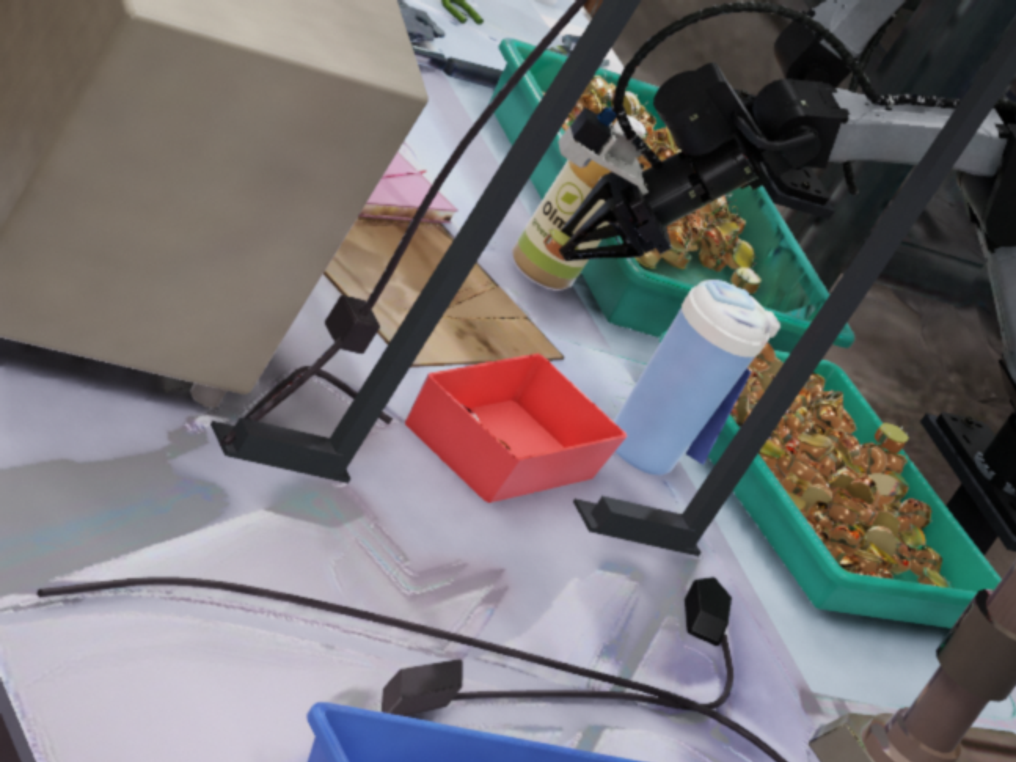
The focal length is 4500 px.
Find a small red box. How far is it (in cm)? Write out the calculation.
Location: (525, 401)
Edge pixels: (450, 369), (573, 483)
Span in the image = sqrt((573 - 450)^2 + (483 - 369)^2) = 168 px
Actual span ≈ 16.2 cm
Distance = focal length * actual span / span in the image = 4500 * 16.2 / 168 = 433.9 cm
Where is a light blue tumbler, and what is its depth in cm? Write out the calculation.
Location: (698, 385)
Edge pixels: (639, 377), (722, 427)
Span in the image = sqrt((722 - 639)^2 + (427 - 377)^2) = 97 px
Actual span ≈ 9.2 cm
Distance = focal length * actual span / span in the image = 4500 * 9.2 / 97 = 426.8 cm
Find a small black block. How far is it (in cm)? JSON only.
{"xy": [699, 597], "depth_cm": 410.0}
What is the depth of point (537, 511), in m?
4.093
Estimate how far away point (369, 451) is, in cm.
401.2
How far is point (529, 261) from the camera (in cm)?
446.8
